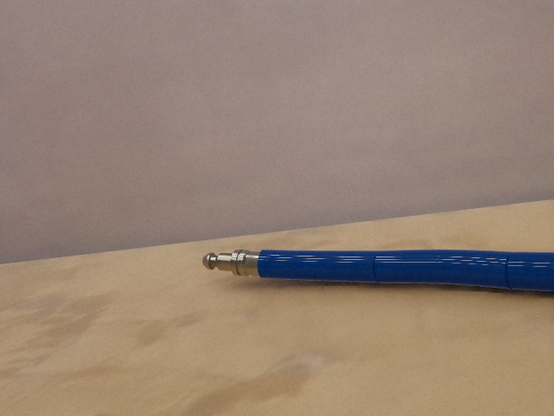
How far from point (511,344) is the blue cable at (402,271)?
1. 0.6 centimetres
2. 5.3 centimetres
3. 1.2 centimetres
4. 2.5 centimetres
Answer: 2. 5.3 centimetres
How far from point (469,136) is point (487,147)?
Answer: 1.0 centimetres
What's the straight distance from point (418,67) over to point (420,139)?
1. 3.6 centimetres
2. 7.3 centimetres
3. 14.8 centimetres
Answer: 1. 3.6 centimetres
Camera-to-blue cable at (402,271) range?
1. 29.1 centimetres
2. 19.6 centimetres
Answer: 2. 19.6 centimetres
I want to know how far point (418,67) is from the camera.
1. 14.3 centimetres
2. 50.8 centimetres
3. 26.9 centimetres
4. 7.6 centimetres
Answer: 3. 26.9 centimetres
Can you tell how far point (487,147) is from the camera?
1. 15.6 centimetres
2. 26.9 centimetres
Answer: 2. 26.9 centimetres
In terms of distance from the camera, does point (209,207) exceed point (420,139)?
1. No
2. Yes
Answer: 2. Yes
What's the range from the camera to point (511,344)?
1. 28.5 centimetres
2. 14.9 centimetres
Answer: 2. 14.9 centimetres
